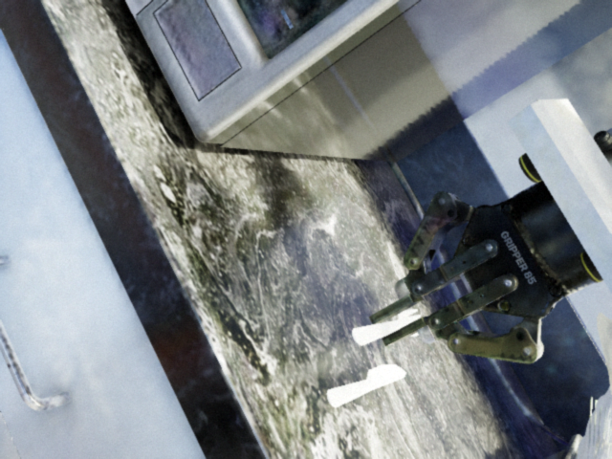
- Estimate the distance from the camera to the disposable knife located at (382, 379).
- 522 millimeters.
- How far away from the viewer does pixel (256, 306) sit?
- 428 millimeters.
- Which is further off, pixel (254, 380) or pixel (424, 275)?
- Pixel (424, 275).
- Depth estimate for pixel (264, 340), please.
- 415 millimeters.
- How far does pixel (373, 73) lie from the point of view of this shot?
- 478 millimeters.
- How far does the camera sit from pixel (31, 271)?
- 444 millimeters.
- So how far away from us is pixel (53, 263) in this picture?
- 436 millimeters.
